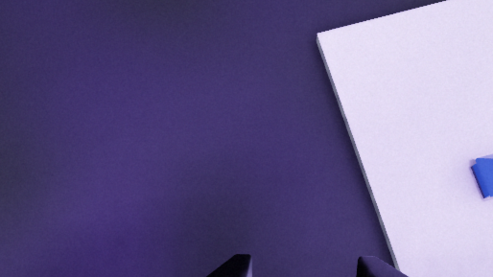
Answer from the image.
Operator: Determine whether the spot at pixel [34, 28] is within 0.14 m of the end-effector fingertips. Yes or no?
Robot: no
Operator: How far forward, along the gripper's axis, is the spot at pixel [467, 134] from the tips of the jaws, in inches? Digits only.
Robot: 5.6
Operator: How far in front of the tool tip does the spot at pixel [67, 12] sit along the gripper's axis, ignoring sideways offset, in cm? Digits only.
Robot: 19.4
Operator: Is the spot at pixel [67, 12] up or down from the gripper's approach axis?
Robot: up
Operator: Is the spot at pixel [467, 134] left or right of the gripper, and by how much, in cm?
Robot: 9.8 to the right
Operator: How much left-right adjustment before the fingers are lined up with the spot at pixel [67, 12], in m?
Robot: 0.137 to the left
